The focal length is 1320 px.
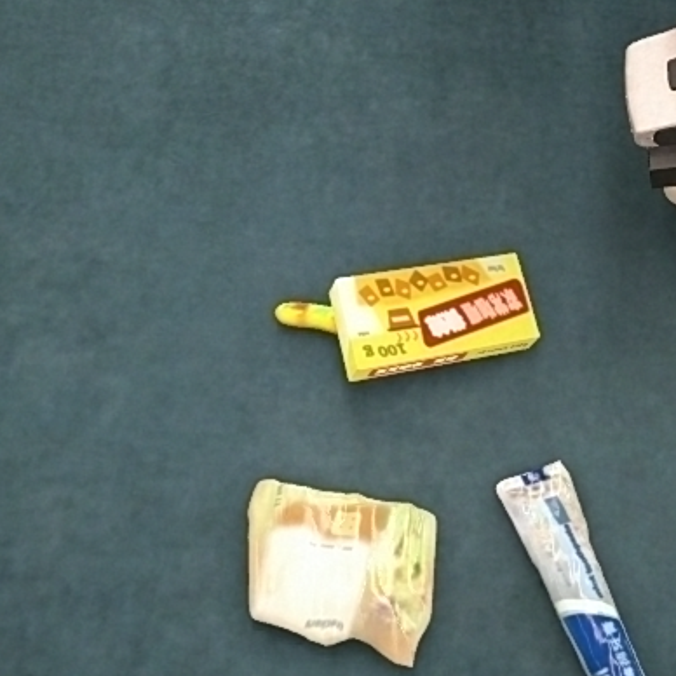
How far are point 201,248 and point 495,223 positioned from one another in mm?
235

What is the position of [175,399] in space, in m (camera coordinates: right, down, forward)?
(-0.123, 0.047, 0.997)

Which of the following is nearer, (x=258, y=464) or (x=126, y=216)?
(x=258, y=464)

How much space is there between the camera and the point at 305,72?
1101 millimetres

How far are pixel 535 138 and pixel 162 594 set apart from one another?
0.469 metres

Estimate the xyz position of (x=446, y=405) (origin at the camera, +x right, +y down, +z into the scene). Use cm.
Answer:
(8.2, 5.1, 99.3)

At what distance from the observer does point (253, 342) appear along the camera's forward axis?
39.88 inches

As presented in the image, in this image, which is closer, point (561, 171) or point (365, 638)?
point (365, 638)

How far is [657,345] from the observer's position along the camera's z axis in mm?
1009

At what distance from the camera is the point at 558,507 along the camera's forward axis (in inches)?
37.30

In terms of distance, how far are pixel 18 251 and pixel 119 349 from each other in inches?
4.68

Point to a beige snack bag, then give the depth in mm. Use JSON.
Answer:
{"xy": [305, 551], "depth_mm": 919}

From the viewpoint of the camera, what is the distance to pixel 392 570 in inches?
35.95

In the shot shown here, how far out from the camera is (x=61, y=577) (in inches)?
37.34

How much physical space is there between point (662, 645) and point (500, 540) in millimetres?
133

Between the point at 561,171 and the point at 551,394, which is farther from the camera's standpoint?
the point at 561,171

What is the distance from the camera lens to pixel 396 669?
3.027ft

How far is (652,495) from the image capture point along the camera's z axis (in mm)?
966
